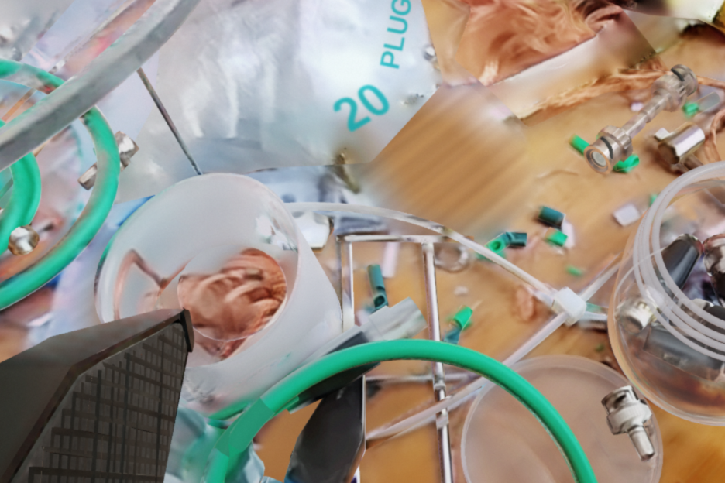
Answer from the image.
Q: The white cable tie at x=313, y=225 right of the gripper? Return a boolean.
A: False
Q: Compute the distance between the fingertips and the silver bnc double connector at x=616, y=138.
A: About 25.9 cm
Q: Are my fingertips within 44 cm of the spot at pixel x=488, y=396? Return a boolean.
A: True
